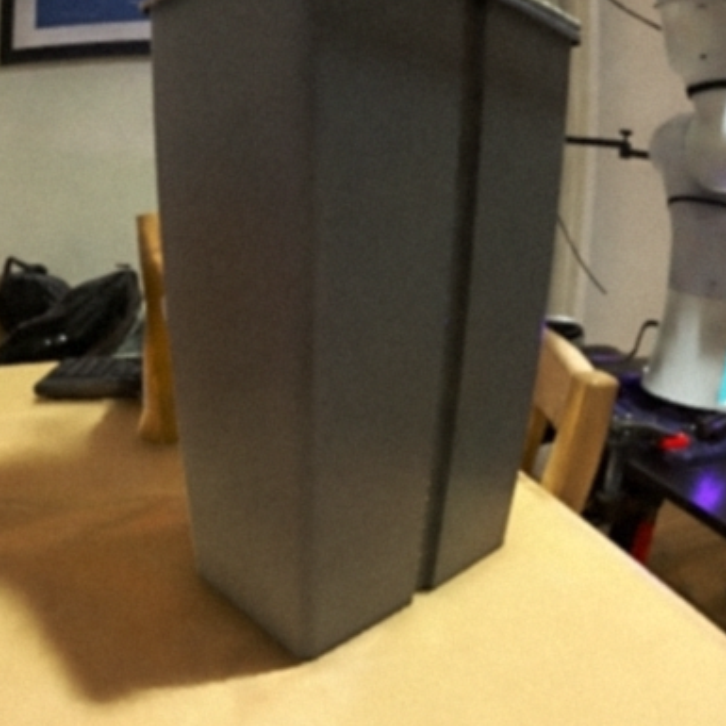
The distance from the camera to the black keyboard seen at (74, 381) is 698 mm.
In terms of distance to the camera, between the spot at pixel (33, 610) and the spot at pixel (246, 55) the larger belongs to the spot at pixel (33, 610).
In camera coordinates, the dark grey bin seen at (280, 55) has a depth of 225 mm.
The camera sees the spot at pixel (478, 372) at a depth of 345 mm.
